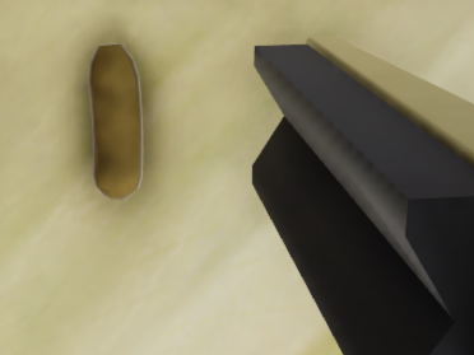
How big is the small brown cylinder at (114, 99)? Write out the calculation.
Physical span: about 2.5 cm
Endpoints: (112, 43), (120, 199)
Span in pixels = sqrt((120 - 112)^2 + (199 - 43)^2) = 156 px
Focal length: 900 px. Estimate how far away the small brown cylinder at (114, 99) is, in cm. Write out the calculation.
Depth = focal length * physical span / span in pixels = 900 * 2.5 / 156 = 14.4 cm
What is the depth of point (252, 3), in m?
0.150
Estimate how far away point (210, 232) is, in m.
0.161
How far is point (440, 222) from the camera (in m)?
0.065
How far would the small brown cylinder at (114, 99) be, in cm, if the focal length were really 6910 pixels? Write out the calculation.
Depth = focal length * physical span / span in pixels = 6910 * 2.5 / 156 = 110.7 cm
